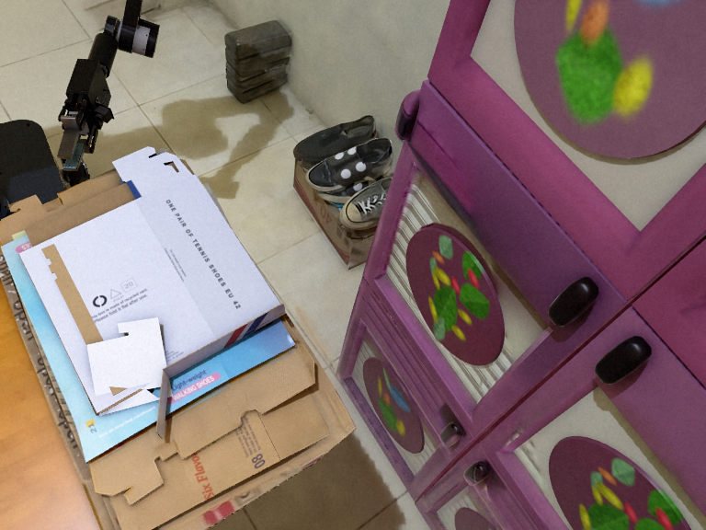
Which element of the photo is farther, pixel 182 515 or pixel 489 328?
pixel 489 328

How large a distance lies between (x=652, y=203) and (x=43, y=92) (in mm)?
2202

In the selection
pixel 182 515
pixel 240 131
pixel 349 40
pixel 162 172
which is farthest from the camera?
pixel 240 131

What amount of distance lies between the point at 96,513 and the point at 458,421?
635 mm

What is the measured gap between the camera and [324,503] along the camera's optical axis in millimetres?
1601

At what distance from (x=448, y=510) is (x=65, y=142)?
112.5 cm

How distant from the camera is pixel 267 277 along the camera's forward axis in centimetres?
193.3

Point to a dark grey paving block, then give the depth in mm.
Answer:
[238,42], 2128 mm

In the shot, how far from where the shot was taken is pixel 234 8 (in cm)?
247.5

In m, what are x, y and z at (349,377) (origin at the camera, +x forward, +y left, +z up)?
(1.671, 0.009, -0.304)

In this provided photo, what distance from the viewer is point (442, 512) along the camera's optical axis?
4.829 ft

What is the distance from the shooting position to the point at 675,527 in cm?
77.1

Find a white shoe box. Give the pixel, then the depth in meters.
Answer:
(147,320), 0.941 meters

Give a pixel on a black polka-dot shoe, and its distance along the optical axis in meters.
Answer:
(340, 173), 1.828 meters

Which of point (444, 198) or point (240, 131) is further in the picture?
point (240, 131)

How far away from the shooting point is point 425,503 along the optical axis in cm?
150.3

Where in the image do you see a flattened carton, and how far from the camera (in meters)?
(222,471), 0.891 meters

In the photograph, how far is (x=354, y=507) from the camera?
160.5 centimetres

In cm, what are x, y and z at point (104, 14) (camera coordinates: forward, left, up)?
(247.7, 99.5, 100.2)

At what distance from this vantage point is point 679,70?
54.2cm

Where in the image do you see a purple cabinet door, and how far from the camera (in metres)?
(426,417), 1.331 metres

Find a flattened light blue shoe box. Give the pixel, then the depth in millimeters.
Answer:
(122,461), 881 millimeters

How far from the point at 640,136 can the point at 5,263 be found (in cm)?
100.0
